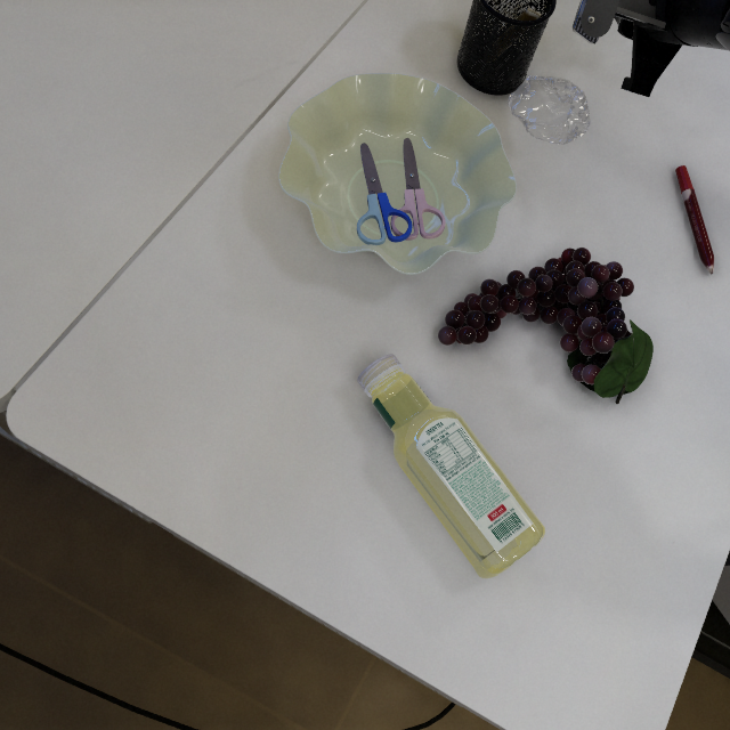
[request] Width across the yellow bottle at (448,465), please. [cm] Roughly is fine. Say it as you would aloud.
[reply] Seven centimetres.
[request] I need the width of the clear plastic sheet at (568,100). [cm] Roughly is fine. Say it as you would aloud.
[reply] Eight centimetres.
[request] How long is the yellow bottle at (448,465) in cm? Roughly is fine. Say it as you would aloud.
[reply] Nineteen centimetres.
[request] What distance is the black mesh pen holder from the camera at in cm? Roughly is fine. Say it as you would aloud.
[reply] Eighty-three centimetres.
